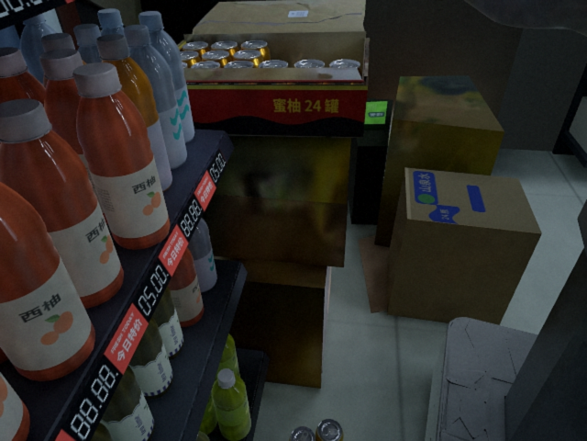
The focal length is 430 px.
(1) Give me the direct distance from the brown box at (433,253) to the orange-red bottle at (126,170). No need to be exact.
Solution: About 0.94 metres.
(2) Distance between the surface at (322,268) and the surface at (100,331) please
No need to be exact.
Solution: About 0.63 metres.
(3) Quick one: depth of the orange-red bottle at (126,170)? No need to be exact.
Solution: About 0.43 metres.
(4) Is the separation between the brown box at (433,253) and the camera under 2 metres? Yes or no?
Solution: Yes.
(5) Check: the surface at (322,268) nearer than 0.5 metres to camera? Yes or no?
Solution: No.
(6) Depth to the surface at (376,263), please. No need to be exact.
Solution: About 1.55 metres.
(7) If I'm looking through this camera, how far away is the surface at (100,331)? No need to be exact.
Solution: About 0.40 metres.
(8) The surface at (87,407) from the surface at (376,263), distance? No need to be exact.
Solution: About 1.28 metres.
